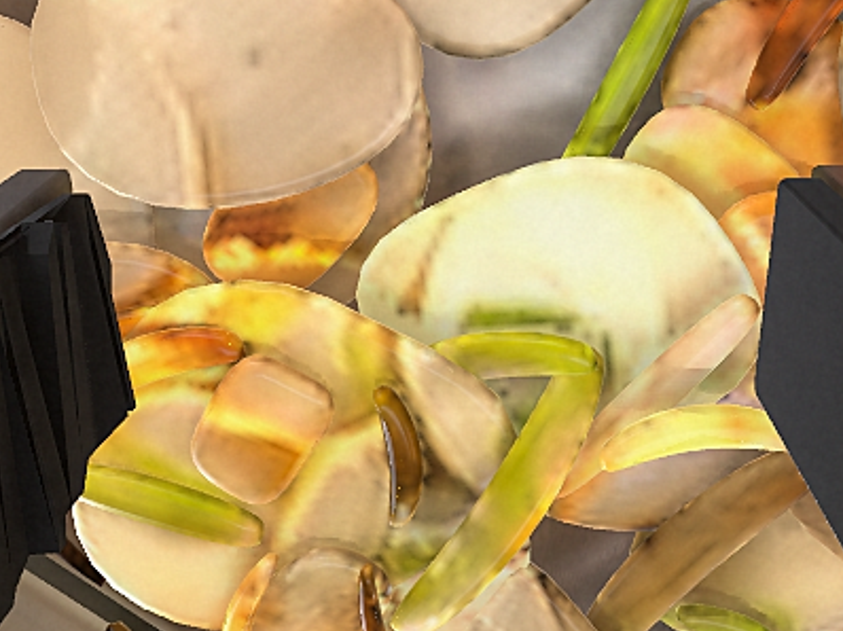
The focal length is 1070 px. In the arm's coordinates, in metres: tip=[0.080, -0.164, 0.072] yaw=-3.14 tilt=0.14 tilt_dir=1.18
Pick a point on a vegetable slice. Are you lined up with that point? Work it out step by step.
Vegetable slice: pixel (280, 60)
Where the gripper would land: (470, 56)
Offset right in the picture ≈ -0.023 m
Offset up in the picture ≈ 0.002 m
Picture right, in the arm's axes = (cos(yaw), sin(yaw)) = (cos(-3.14), sin(-3.14)) = (-1.000, -0.002)
Picture up, in the arm's axes = (-sin(yaw), cos(yaw)) = (0.002, -1.000)
Move = offset right × picture right + offset up × picture up = -0.023 × (-1.000, -0.002) + 0.002 × (0.002, -1.000) = (0.023, -0.002) m
Target = tip + move = (0.080, -0.164) + (0.023, -0.002) = (0.103, -0.166) m
Length of the move = √(0.023² + (-0.002)²) = 0.023 m
Lined up (within 0.02 m)? 0.023 ≥ 0.02, so no
